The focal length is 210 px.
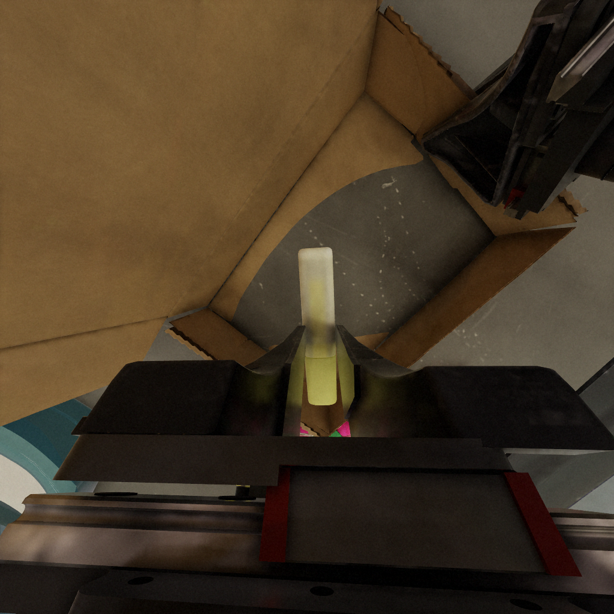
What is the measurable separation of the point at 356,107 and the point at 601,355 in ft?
1.194

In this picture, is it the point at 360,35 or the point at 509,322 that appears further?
the point at 509,322

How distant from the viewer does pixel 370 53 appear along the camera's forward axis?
146mm

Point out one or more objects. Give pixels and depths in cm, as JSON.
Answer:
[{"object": "yellow highlighter pen", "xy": [317, 282], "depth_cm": 13.5}]

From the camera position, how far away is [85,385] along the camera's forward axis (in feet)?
0.476

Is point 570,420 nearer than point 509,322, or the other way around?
point 570,420

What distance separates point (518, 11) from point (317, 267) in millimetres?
263

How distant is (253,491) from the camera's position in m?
0.062

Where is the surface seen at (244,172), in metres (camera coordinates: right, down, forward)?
(-0.040, -0.085, 0.131)

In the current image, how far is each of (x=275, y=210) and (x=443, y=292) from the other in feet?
0.625

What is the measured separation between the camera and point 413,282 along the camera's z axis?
0.719 ft

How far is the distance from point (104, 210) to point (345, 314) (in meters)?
0.201

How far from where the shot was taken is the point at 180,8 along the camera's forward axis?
6.4 centimetres

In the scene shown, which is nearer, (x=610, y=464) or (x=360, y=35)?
(x=360, y=35)

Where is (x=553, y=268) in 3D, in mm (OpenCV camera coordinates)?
(247, -39, 207)

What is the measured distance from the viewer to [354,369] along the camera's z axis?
78 millimetres

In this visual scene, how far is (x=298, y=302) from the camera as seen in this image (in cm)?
23.3

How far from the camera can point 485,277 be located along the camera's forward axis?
177mm
